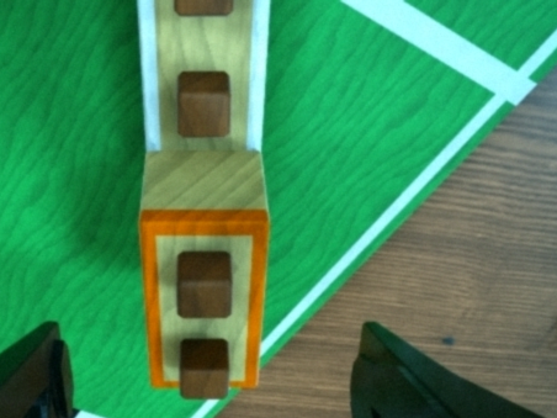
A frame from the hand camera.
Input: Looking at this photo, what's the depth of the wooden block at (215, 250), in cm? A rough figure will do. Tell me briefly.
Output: Roughly 18 cm from the viewpoint.
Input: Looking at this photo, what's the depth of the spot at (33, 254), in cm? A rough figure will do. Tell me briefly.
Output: Estimated at 24 cm.
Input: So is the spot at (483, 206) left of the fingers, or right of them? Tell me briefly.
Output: Right, no doubt.
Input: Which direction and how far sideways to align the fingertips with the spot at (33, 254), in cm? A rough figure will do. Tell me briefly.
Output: Probably 6 cm left.
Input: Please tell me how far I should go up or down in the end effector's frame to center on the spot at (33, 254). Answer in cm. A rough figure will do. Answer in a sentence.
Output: You'd move 3 cm down.
